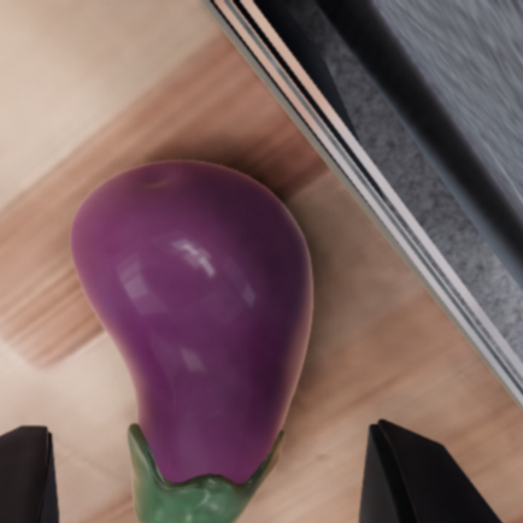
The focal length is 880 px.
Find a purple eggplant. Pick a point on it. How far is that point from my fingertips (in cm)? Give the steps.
Where the fingertips would meet: pixel (211, 475), depth ≈ 14.8 cm
Purple eggplant: pixel (206, 400), depth ≈ 14.3 cm
Forward = object depth - fingertip depth = 14.3 - 14.8 = -0.5 cm
Right of the fingertips ≈ -0.1 cm
Down from the fingertips ≈ -1.3 cm
Total distance = √(forward² + right² + down²) = √((-0.5)² + (-0.1)² + (-1.3)²) = 1.4 cm
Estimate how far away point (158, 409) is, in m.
0.15
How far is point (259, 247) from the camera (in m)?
0.13
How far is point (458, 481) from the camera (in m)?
0.13
